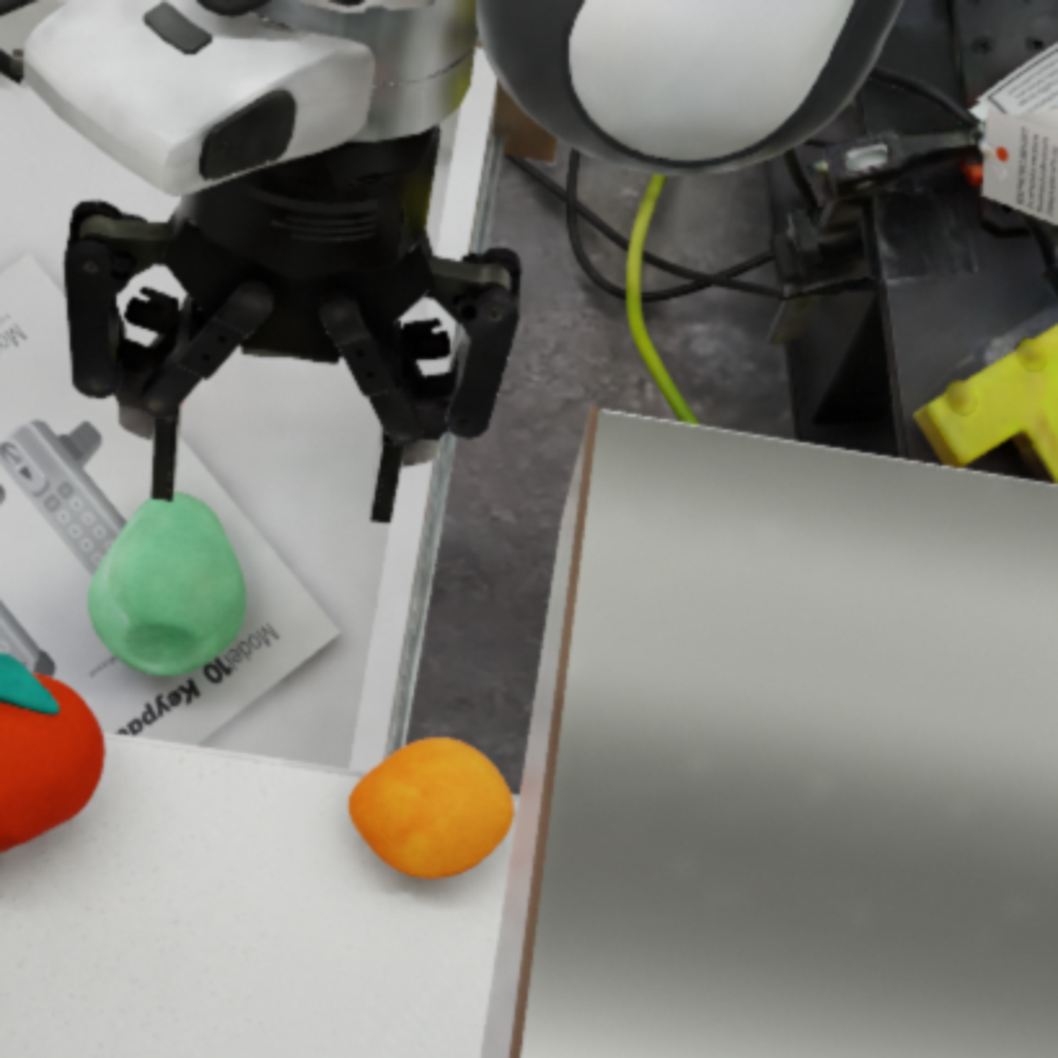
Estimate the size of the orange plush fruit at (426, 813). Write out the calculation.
Physical size ≈ 5.3 cm
Opposite edges: (382, 858), (486, 755)
Size in pixels = √((486 − 382)² + (858 − 755)²) = 146 px
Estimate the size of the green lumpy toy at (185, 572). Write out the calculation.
Physical size ≈ 7.4 cm
Opposite edges: (124, 664), (219, 521)
Size in pixels = √((219 − 124)² + (664 − 521)²) = 172 px
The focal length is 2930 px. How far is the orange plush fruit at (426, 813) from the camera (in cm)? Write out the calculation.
Depth = focal length × physical size ÷ size in pixels = 2930 × 5.3 ÷ 146 = 106.4 cm
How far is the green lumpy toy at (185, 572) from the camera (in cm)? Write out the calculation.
Depth = focal length × physical size ÷ size in pixels = 2930 × 7.4 ÷ 172 = 126.1 cm
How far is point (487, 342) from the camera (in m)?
0.93
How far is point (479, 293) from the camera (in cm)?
92.2
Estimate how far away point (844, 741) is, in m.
0.44
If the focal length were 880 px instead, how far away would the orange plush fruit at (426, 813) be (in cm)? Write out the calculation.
Depth = focal length × physical size ÷ size in pixels = 880 × 5.3 ÷ 146 = 31.9 cm
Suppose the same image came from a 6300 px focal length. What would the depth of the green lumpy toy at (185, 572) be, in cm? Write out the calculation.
Depth = focal length × physical size ÷ size in pixels = 6300 × 7.4 ÷ 172 = 271.0 cm
